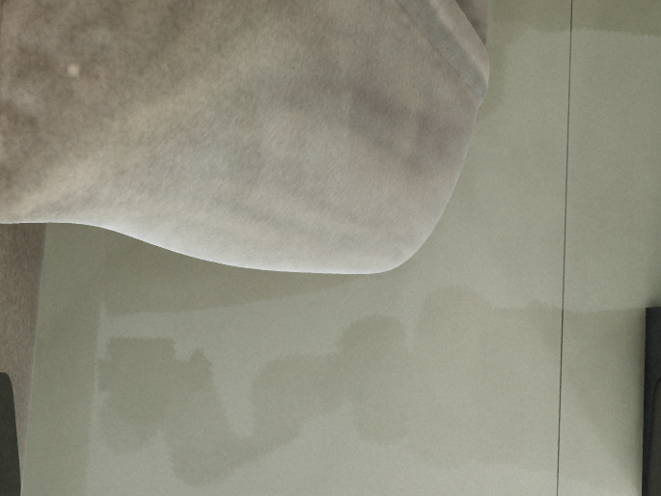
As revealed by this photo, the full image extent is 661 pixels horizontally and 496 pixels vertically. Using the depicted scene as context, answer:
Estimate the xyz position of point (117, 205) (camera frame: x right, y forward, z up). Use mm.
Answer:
(-59, 297, 12)

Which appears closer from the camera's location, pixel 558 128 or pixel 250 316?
pixel 250 316

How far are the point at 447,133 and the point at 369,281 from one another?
22.4 centimetres

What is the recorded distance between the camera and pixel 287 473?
0.755 metres

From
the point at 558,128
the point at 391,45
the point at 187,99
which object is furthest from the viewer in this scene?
the point at 558,128

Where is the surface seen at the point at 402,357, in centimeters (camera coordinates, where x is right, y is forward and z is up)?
(5.1, 77.6, -7.8)

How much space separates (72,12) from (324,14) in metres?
0.110

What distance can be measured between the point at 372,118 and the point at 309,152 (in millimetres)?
61

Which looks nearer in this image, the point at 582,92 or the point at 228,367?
the point at 228,367

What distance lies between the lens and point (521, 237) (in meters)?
0.799

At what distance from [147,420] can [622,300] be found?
35.6 centimetres

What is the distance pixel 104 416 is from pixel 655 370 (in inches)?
15.38

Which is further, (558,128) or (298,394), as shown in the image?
(558,128)

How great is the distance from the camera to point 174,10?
284 millimetres

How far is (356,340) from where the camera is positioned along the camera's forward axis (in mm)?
772

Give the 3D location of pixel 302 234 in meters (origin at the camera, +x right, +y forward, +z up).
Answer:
(-0.012, 0.447, 0.005)

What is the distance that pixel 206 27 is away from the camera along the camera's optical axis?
294 mm

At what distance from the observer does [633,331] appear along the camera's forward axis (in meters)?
0.807

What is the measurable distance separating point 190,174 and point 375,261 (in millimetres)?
283

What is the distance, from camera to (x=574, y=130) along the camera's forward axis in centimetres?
81.4

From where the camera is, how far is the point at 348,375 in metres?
0.769

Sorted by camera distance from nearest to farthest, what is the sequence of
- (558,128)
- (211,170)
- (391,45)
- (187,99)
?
(187,99)
(211,170)
(391,45)
(558,128)

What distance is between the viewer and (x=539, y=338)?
2.608 ft
